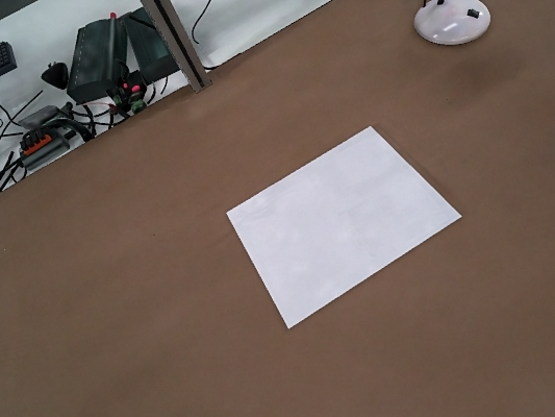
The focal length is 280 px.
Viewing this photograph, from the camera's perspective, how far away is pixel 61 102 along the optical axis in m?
0.69

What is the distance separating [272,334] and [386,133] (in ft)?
1.23

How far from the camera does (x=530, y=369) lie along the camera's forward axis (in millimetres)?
316

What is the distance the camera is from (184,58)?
0.54 metres

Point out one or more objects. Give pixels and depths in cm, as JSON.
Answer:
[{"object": "white desk lamp", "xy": [429, 22], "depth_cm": 53.9}]

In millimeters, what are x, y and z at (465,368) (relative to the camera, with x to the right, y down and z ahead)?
(227, 192, 328)

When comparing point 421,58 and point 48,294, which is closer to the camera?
point 48,294

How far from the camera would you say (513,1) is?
1.803 feet

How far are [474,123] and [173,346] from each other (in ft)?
1.94

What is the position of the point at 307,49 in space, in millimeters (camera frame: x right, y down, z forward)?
(67, -347, 603)

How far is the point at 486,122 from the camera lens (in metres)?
0.45

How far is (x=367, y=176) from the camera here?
45.1 cm

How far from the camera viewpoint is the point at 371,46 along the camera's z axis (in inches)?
22.50

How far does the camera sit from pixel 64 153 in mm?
615

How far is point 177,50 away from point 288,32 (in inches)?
10.50

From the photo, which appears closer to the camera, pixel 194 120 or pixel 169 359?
pixel 169 359

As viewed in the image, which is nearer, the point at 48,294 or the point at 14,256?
the point at 48,294

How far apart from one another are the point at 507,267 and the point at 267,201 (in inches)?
13.86
